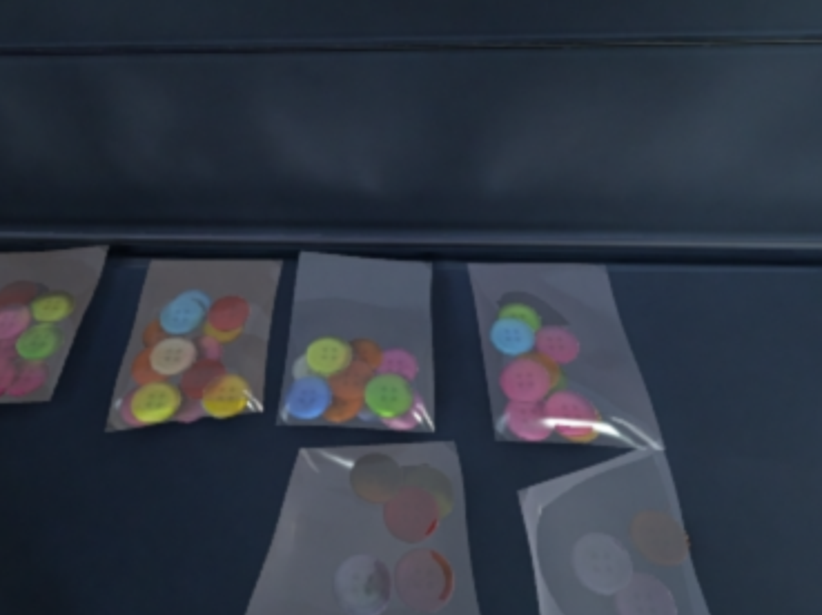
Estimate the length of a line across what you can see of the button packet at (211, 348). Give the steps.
Physical span: about 4.7 cm
Edges: (131, 338), (266, 356)
Apparent span = sqrt((266 - 131)^2 + (356 - 338)^2) = 136 px
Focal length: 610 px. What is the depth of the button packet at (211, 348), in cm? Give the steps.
Depth = focal length * physical span / apparent span = 610 * 4.7 / 136 = 21.1 cm
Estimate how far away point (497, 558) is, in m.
0.17
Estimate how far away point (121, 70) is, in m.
0.20
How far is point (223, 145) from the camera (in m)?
0.22
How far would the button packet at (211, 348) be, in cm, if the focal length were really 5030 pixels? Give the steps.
Depth = focal length * physical span / apparent span = 5030 * 4.7 / 136 = 173.8 cm
